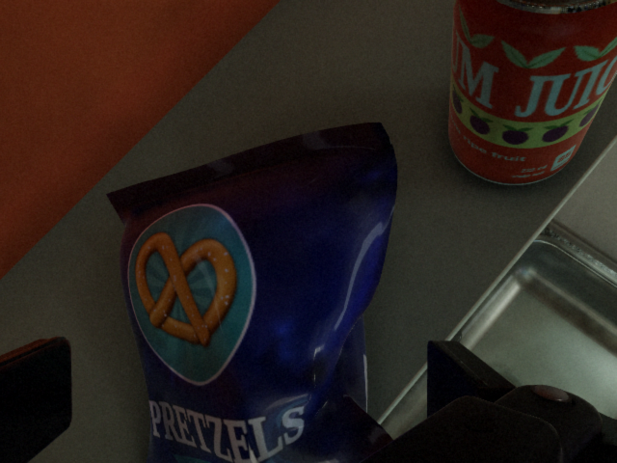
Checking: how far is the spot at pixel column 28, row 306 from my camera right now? The camera is 257 mm from the spot at pixel column 28, row 306.
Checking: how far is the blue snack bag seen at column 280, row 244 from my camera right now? The camera is 153 mm from the blue snack bag seen at column 280, row 244.
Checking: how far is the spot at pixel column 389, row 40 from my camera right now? The camera is 264 mm from the spot at pixel column 389, row 40.
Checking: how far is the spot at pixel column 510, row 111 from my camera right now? The camera is 167 mm from the spot at pixel column 510, row 111.
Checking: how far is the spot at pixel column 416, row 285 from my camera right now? The camera is 212 mm from the spot at pixel column 416, row 285.
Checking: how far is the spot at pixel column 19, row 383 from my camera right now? The camera is 96 mm from the spot at pixel column 19, row 383.
